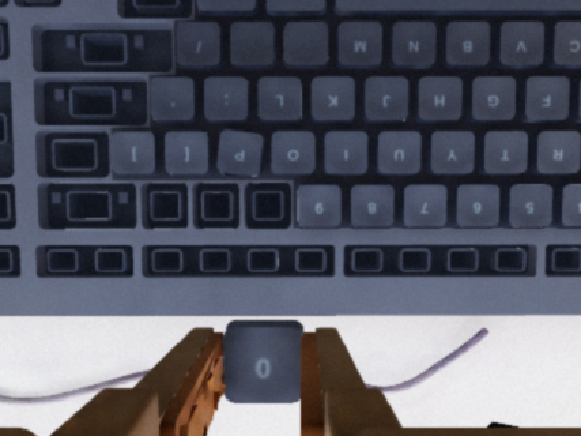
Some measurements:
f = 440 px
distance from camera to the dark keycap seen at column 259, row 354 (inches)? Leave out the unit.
3.4
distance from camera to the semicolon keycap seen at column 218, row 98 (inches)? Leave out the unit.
6.3
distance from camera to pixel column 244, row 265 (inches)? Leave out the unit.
6.8
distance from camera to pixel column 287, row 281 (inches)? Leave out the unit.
6.6
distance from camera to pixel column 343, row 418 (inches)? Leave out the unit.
1.8
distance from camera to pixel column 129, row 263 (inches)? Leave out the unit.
6.8
